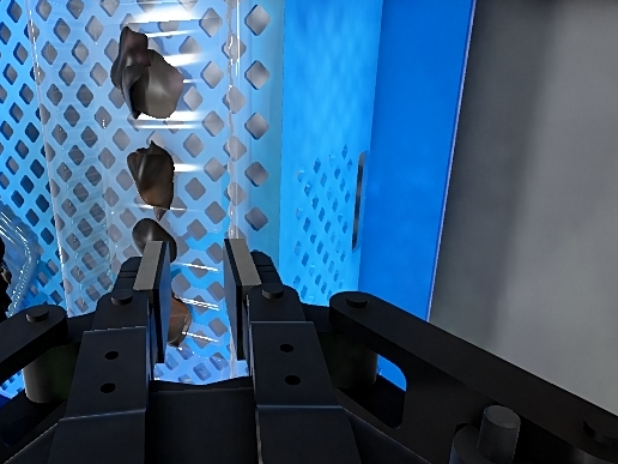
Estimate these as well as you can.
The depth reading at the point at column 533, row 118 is 36 cm.
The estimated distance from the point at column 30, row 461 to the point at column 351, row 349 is 7 cm.
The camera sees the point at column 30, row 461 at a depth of 7 cm.
